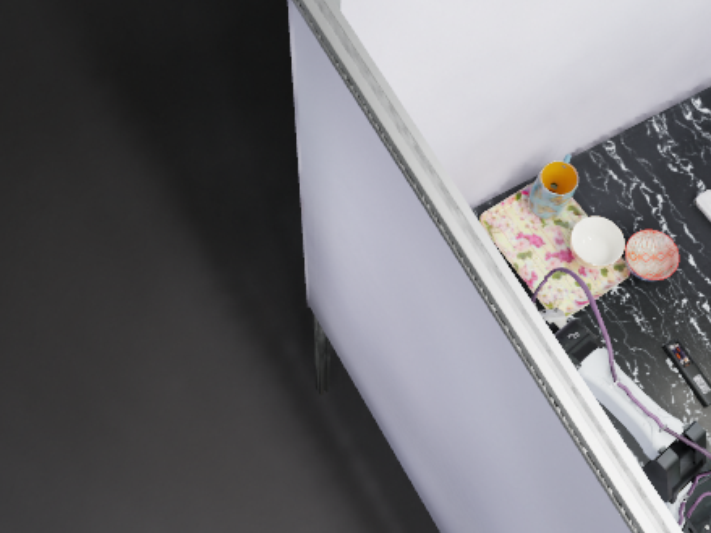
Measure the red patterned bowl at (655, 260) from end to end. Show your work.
Actual size ≈ 11.1 cm
Edge pixels: (625, 255), (678, 255)
Size in the image = 678 - 625 = 53 px
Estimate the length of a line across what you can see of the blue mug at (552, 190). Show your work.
Actual size ≈ 14.7 cm
Edge pixels: (539, 217), (570, 155)
Size in the image = sqrt((570 - 539)^2 + (217 - 155)^2) = 69 px
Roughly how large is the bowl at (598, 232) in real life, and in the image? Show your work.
Actual size ≈ 11.5 cm
Edge pixels: (570, 243), (624, 243)
Size in the image = 624 - 570 = 54 px
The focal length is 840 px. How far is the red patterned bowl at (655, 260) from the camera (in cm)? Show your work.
Depth = focal length * actual size / size in the image = 840 * 11.1 / 53 = 175.9 cm
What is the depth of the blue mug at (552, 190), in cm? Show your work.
Depth = focal length * actual size / size in the image = 840 * 14.7 / 69 = 179.0 cm
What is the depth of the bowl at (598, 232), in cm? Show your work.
Depth = focal length * actual size / size in the image = 840 * 11.5 / 54 = 178.9 cm
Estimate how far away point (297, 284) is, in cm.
260.6
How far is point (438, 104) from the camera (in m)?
1.384
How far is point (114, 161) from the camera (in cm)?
270.7
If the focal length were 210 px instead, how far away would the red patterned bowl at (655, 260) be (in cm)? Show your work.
Depth = focal length * actual size / size in the image = 210 * 11.1 / 53 = 44.0 cm
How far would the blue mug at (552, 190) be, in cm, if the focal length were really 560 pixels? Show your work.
Depth = focal length * actual size / size in the image = 560 * 14.7 / 69 = 119.3 cm
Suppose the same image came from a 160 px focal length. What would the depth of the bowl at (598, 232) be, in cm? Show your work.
Depth = focal length * actual size / size in the image = 160 * 11.5 / 54 = 34.1 cm
